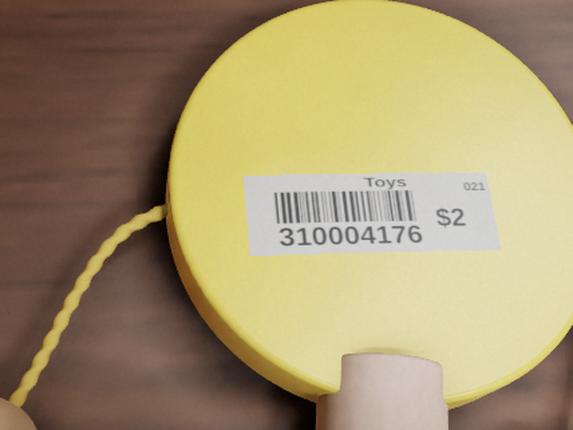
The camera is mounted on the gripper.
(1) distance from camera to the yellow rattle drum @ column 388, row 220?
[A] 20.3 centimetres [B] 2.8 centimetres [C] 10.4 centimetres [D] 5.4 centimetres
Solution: [C] 10.4 centimetres
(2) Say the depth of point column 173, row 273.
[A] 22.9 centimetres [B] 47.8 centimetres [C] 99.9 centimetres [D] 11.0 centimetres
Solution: [D] 11.0 centimetres
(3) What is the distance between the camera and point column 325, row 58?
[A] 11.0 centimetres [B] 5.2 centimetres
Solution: [A] 11.0 centimetres
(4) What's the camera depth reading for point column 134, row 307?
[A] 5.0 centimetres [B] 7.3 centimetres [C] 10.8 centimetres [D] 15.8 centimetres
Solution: [C] 10.8 centimetres
